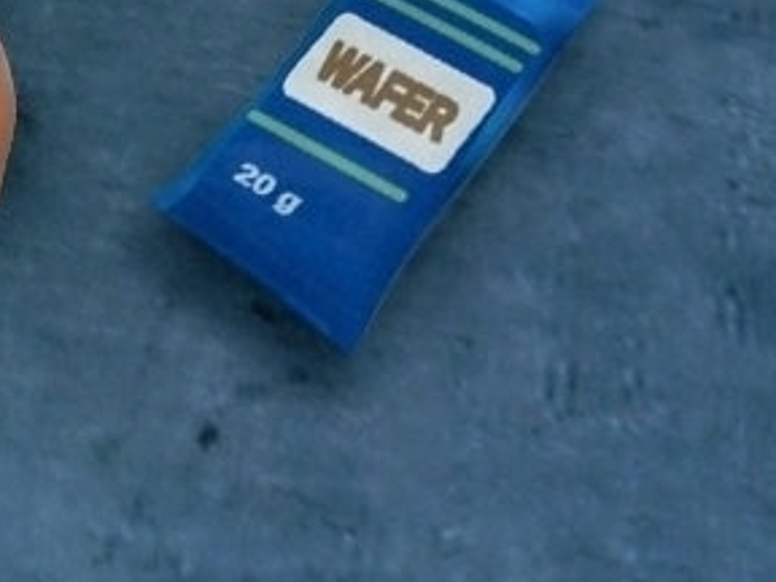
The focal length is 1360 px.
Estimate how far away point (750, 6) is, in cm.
39.7
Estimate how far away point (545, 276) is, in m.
0.347
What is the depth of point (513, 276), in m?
0.345
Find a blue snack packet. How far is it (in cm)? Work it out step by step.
Pixel: (324, 154)
Endpoints: (296, 43), (476, 169)
Size in the image = sqrt((476 - 296)^2 + (169 - 43)^2) = 220 px
True size: about 5.5 cm
Distance from the camera = focal length * true size / size in the image = 1360 * 5.5 / 220 = 34.0 cm
